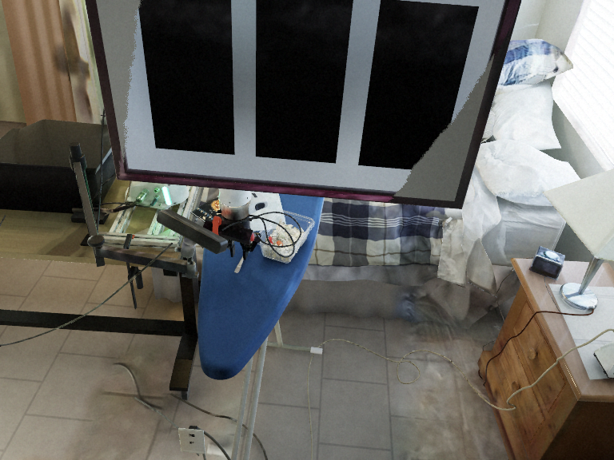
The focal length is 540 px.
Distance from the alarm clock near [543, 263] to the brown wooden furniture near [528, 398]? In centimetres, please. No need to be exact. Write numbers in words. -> Fifty-two centimetres
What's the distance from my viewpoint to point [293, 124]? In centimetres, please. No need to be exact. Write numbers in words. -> Ninety-three centimetres
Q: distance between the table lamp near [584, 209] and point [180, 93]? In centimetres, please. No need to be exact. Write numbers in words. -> One hundred thirty-five centimetres
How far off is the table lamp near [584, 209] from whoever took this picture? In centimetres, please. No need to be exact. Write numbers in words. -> One hundred seventy centimetres
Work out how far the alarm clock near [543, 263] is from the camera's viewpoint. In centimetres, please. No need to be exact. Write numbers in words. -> Two hundred four centimetres
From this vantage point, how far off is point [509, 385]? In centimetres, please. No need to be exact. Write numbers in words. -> Two hundred twenty-one centimetres
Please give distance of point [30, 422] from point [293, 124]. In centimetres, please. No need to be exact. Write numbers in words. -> One hundred eighty-nine centimetres
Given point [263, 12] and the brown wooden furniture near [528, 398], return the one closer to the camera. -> Point [263, 12]
